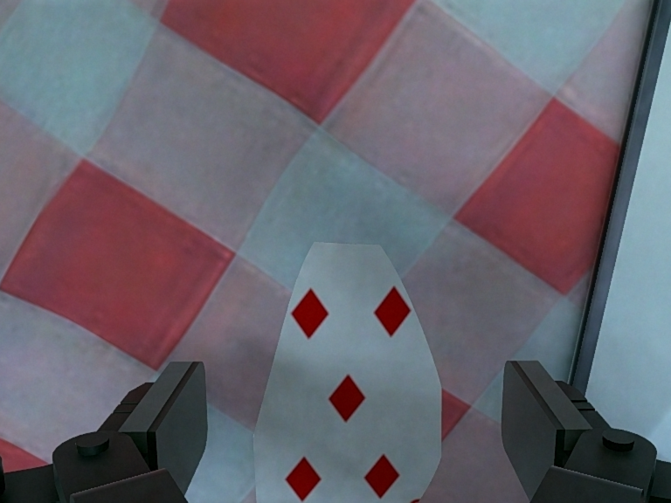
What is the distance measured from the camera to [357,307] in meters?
0.18

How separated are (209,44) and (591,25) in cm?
9.9

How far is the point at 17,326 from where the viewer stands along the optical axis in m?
0.18

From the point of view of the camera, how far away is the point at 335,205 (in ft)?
0.57

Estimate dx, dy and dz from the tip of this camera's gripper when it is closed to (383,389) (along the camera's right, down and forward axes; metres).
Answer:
(0.009, 0.005, 0.031)

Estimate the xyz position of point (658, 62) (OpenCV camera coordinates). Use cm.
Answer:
(8.2, -4.8, 16.1)

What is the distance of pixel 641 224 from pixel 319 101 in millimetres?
92

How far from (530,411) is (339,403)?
69mm

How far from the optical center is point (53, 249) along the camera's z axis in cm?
17.8

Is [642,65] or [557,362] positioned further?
[557,362]

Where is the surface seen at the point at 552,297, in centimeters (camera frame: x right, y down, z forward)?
(6.1, 1.3, 17.9)

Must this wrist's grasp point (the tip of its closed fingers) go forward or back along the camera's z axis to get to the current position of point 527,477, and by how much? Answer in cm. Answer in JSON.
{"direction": "back", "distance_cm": 2.2}

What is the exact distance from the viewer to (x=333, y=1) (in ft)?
0.54

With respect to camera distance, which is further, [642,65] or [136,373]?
[136,373]

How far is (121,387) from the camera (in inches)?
7.32

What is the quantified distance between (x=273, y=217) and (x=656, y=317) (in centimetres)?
10.9

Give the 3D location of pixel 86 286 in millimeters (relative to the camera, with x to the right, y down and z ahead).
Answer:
(-68, 10, 180)

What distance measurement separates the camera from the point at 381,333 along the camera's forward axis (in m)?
0.18

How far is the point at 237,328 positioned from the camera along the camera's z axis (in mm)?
182

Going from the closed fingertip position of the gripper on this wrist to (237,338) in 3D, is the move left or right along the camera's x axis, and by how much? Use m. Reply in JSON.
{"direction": "left", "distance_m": 0.032}

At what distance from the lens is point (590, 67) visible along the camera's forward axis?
0.545 feet

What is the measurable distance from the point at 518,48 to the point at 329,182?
6.0 cm

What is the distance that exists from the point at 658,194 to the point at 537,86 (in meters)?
0.04

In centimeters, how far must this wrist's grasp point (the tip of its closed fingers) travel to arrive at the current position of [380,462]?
4.5
